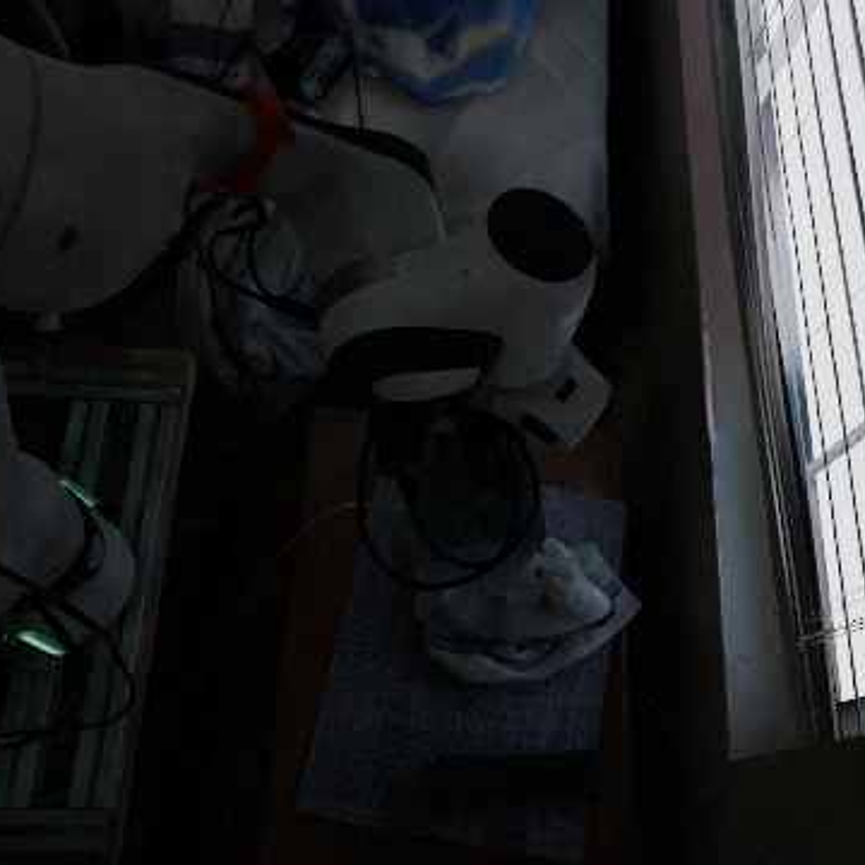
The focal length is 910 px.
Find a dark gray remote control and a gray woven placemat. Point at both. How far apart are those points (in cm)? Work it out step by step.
Dark gray remote control: pixel (517, 779), depth ≈ 103.3 cm
Gray woven placemat: pixel (366, 770), depth ≈ 103.5 cm
Difference in the image plane ≈ 17.2 cm
Depth difference = 103.5 - 103.3 = 0.2 cm
Distance = sqrt(difference in the image plane^2 + depth difference^2) = sqrt(17.2^2 + 0.2^2) = 17.2 cm
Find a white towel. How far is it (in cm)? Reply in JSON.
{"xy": [467, 657], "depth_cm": 107.8}
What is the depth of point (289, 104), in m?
1.37
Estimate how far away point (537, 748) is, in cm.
107.3
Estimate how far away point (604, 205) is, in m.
1.41
